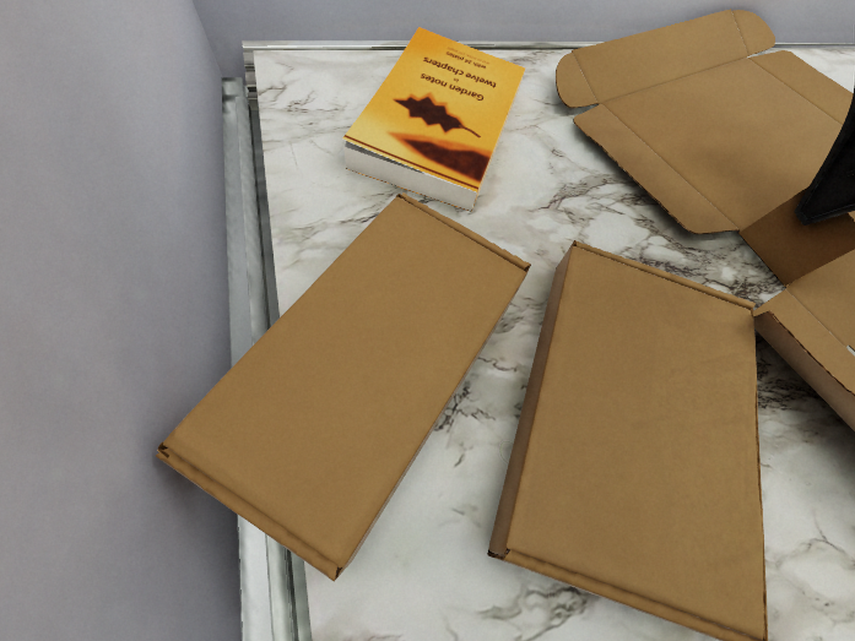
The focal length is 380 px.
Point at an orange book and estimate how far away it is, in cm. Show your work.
Pixel: (416, 112)
Edge pixels: (374, 94), (497, 142)
Size in the image = sqrt((497 - 374)**2 + (142 - 94)**2) = 132 px
Real size ~ 10.8 cm
Depth = focal length * real size / size in the image = 380 * 10.8 / 132 = 31.1 cm
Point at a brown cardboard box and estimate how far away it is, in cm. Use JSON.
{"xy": [276, 445], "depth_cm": 16.4}
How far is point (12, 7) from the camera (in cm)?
13.1
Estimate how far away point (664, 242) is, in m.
0.318
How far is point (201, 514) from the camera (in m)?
0.197
